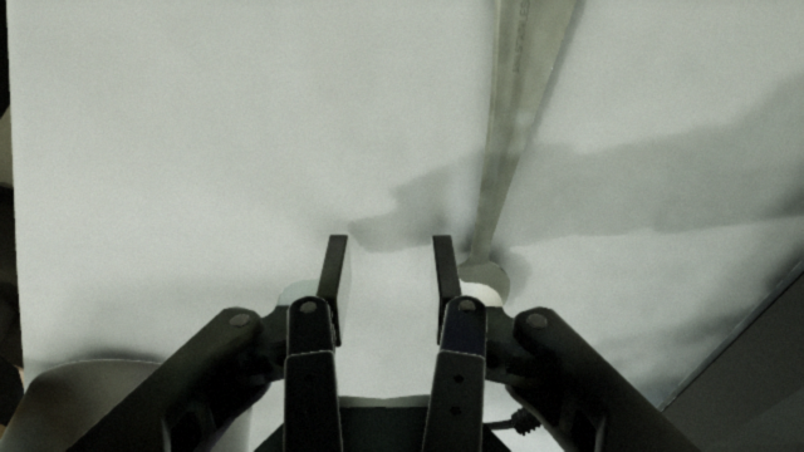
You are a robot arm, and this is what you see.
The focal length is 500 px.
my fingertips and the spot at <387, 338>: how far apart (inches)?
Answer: 4 inches
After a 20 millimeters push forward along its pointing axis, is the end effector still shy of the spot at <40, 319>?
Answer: Yes
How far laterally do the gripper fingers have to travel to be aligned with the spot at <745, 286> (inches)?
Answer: Right 6 inches
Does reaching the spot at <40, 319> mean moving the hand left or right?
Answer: Left
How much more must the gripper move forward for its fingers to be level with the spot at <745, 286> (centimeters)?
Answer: 2 centimeters
